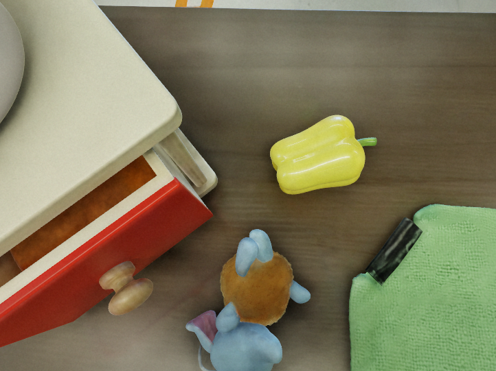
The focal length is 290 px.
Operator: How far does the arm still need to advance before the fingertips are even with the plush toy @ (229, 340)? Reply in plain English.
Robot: Approx. 2.9 cm.
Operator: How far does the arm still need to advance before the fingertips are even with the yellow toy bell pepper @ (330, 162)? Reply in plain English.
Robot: Approx. 6.5 cm.
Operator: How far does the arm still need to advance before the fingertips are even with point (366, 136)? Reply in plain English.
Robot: Approx. 11.7 cm.
